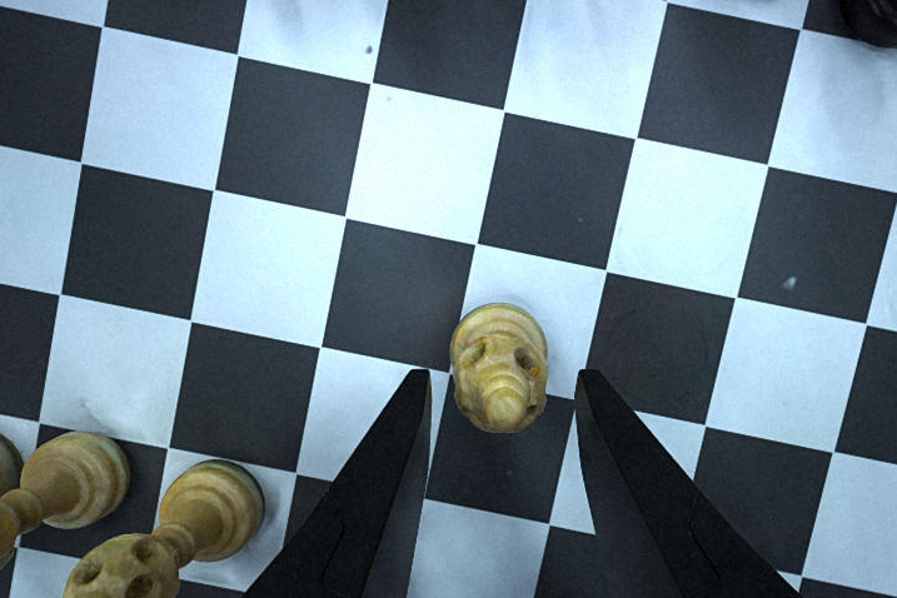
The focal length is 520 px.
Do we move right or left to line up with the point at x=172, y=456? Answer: left
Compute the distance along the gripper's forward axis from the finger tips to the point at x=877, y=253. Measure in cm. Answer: about 5.2 cm
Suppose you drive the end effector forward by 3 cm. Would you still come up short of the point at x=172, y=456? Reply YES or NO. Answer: NO
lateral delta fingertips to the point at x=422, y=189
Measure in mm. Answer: left: 22 mm
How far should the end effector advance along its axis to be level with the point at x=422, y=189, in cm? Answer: about 6.4 cm
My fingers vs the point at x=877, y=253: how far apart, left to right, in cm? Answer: right: 11.3 cm
